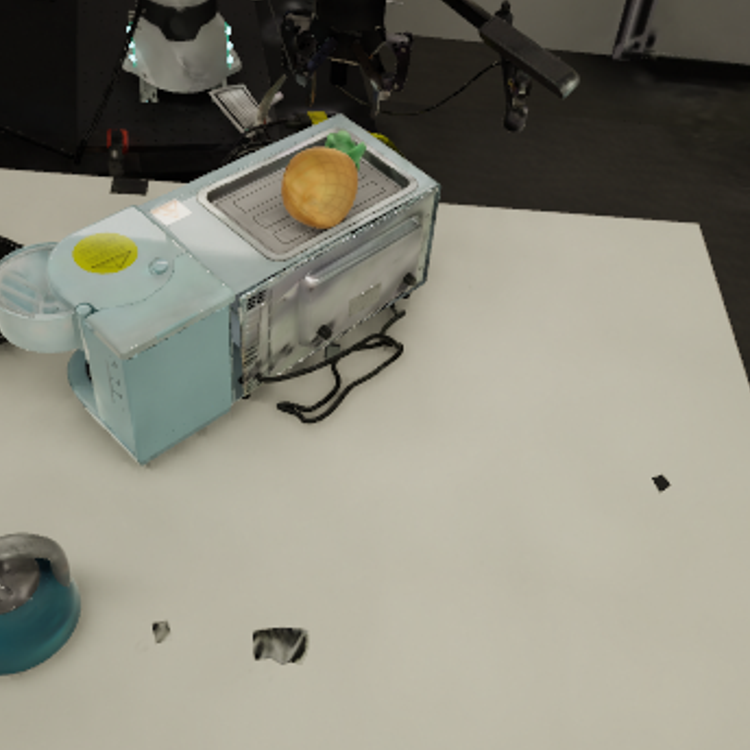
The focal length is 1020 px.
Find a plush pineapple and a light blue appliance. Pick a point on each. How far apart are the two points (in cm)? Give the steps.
Plush pineapple: pixel (315, 186), depth ≈ 110.4 cm
Light blue appliance: pixel (142, 312), depth ≈ 102.2 cm
Gap across the image ≈ 21.3 cm
Depth gap = 110.4 − 102.2 = 8.2 cm
Distance = √(gap across the image² + depth gap²) = √(21.3² + 8.2²) = 22.8 cm
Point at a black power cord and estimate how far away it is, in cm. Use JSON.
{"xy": [293, 408], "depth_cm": 123.0}
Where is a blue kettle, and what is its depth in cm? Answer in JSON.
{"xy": [11, 631], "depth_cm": 94.1}
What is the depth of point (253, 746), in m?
0.964
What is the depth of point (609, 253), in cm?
152.0
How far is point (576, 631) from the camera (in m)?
1.099
